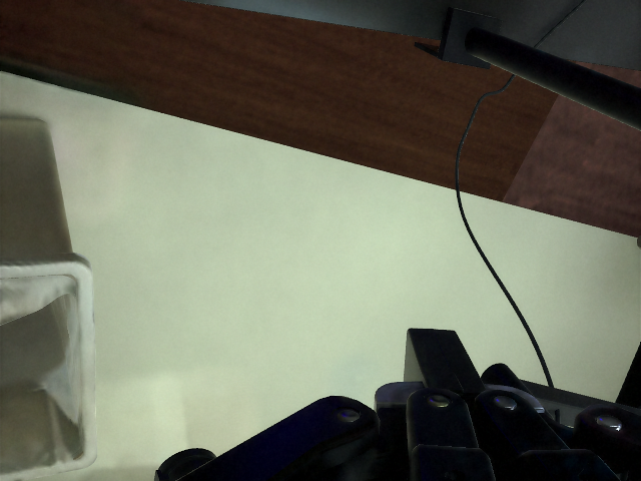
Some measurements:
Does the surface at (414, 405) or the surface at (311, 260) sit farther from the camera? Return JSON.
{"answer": "surface at (311, 260)"}
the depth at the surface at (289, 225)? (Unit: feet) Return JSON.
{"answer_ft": 5.7}
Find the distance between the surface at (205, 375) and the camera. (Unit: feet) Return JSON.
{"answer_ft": 6.2}
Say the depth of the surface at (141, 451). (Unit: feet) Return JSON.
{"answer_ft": 6.4}
